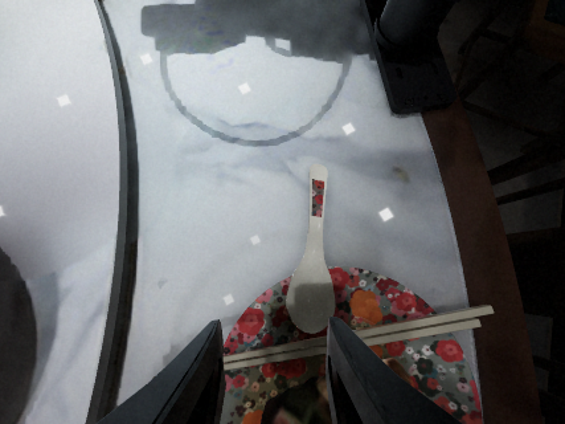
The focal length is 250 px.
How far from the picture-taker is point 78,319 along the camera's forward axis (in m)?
0.198

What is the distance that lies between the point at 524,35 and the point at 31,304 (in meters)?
1.184

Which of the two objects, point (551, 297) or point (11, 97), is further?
point (551, 297)

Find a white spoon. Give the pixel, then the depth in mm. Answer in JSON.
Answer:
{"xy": [316, 286], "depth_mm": 212}

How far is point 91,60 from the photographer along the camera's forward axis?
25.5 cm

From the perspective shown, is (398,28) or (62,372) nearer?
(62,372)

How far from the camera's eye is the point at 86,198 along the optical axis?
22.1 cm

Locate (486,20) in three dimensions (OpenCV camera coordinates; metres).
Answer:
(0.844, -0.790, 1.041)

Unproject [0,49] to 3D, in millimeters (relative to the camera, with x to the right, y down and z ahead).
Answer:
(-299, -171, 257)

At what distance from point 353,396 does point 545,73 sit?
1.727 m

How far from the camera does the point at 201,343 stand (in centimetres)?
7.2

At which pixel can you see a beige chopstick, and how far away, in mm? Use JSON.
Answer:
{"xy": [439, 318], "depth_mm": 205}

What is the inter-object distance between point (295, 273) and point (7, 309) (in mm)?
239

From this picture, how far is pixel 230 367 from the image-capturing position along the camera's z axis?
195 mm

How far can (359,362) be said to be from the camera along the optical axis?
0.063 metres

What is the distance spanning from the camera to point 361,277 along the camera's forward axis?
22.0cm

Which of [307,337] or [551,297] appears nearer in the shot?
[307,337]

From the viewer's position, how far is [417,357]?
0.216m

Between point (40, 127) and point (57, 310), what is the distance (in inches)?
6.88
